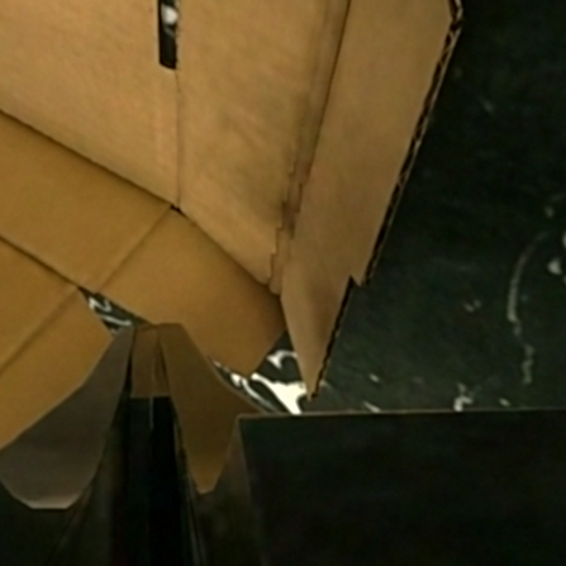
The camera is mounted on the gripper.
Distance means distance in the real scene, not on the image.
point <426, 214> ↔ point <351, 277> distance - 1.1 inches
viewer distance to point <351, 277> - 5.2 inches
point <480, 213> camera depth - 5.8 inches
camera-to-point <310, 256> distance - 6.0 inches
distance point <350, 105> to point <266, 364> - 4.4 inches
point <350, 105> vs point <426, 214> closest - point <350, 105>
